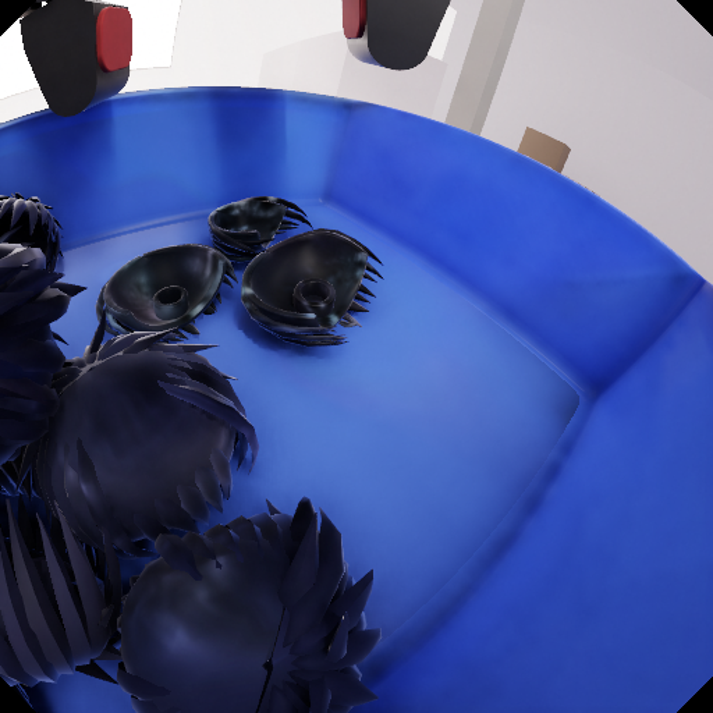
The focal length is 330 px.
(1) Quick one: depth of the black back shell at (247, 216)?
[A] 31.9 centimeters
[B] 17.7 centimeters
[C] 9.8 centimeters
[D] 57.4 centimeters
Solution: [B]
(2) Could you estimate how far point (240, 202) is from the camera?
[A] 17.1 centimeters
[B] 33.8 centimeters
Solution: [A]
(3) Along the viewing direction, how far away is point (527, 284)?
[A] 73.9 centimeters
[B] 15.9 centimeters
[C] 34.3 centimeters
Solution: [B]
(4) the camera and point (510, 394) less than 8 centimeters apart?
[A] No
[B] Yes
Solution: [A]
